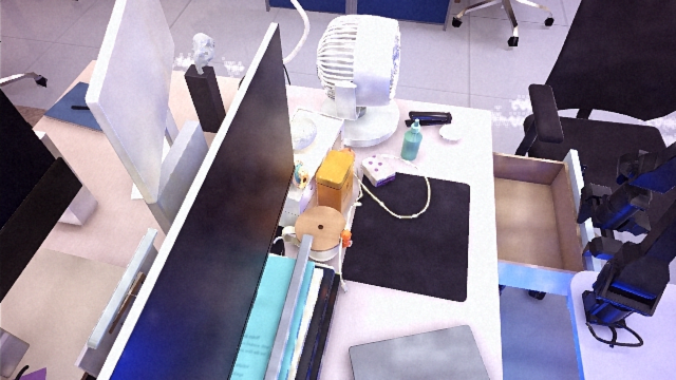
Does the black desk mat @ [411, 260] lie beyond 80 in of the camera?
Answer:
No
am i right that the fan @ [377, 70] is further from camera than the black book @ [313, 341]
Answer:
Yes
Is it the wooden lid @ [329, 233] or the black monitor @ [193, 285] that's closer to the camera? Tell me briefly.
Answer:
The black monitor is closer to the camera.
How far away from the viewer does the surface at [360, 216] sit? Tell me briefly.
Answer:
The camera is 37.1 in from the surface at [360, 216].
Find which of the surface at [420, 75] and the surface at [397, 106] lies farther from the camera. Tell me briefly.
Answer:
the surface at [420, 75]
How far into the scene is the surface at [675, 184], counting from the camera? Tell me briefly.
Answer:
Estimated at 30.3 in.
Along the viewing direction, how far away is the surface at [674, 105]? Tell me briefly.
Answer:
Its depth is about 56.7 in.
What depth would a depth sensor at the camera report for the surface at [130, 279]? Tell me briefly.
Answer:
It's 25.0 in away.
